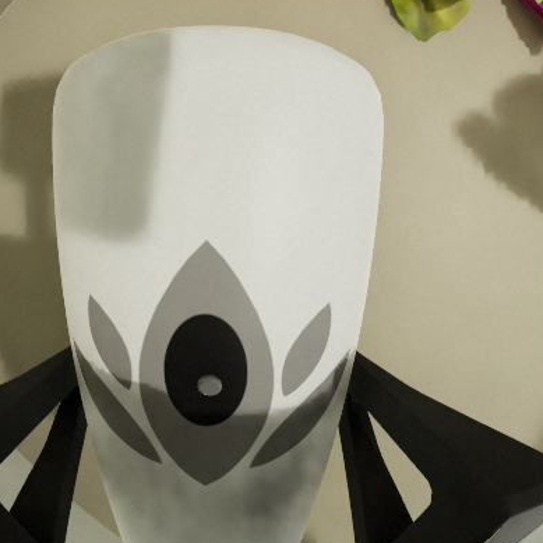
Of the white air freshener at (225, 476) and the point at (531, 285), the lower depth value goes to the white air freshener at (225, 476).
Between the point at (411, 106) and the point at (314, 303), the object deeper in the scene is the point at (411, 106).
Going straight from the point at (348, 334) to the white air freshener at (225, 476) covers 1.6 in.
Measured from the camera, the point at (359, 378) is 3.8 in away.
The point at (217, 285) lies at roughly 2.3 in from the camera.
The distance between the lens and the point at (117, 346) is 2.5 in.
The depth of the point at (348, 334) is 3.0 in.
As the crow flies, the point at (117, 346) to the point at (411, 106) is 5.5 in.
